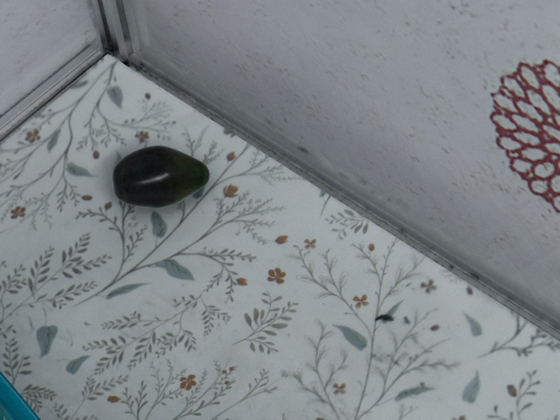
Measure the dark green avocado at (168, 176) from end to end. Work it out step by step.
Actual size ≈ 9.1 cm
Endpoints: (111, 176), (209, 176)
Apparent size = 209 − 111 = 98 px
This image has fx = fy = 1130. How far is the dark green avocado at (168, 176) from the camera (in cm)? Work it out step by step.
Distance = focal length × actual size ÷ apparent size = 1130 × 9.1 ÷ 98 = 104.9 cm
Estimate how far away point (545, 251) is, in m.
1.010
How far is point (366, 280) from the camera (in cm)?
101.6
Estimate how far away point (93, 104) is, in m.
1.152
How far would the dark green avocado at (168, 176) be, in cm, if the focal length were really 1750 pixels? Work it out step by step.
Distance = focal length × actual size ÷ apparent size = 1750 × 9.1 ÷ 98 = 162.5 cm
